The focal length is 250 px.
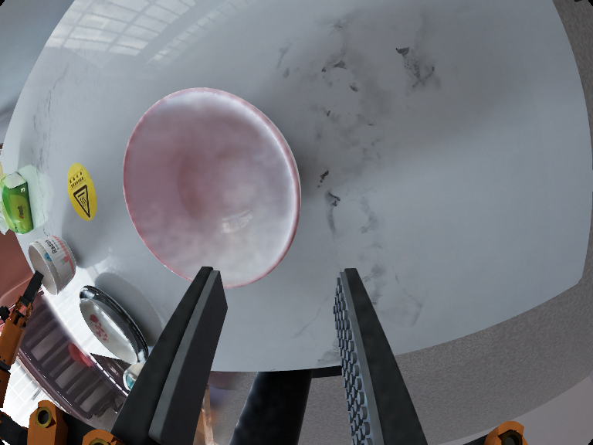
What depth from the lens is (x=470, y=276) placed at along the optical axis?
23.3cm

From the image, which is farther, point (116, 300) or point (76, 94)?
point (116, 300)

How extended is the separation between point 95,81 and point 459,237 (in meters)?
0.484

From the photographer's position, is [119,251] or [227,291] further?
[119,251]

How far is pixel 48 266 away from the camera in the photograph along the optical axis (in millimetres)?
287

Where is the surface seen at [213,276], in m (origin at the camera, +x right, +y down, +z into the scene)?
(-0.029, 0.019, 0.085)

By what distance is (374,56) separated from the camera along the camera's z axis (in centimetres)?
17.7

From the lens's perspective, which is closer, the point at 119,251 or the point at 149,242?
the point at 149,242

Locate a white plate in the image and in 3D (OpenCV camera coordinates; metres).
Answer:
(97, 318), at (-0.431, 0.208, 0.400)

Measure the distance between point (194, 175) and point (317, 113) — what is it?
13.1 centimetres

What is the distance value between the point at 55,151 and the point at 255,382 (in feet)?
2.266

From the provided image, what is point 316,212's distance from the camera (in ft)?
0.789

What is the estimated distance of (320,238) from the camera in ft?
0.820

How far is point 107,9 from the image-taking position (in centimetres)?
18.3

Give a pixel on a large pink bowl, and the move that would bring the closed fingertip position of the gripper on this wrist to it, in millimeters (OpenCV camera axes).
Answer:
[226, 220], offset (-62, -28, 147)

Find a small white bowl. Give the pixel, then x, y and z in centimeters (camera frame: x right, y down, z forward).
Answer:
(52, 244), at (-45.3, 4.1, 31.1)

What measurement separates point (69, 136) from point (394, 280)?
50.4 cm

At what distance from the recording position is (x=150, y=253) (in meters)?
0.308

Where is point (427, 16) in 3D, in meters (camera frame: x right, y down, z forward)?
(0.116, -0.183, 0.150)

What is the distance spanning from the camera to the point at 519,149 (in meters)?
0.174
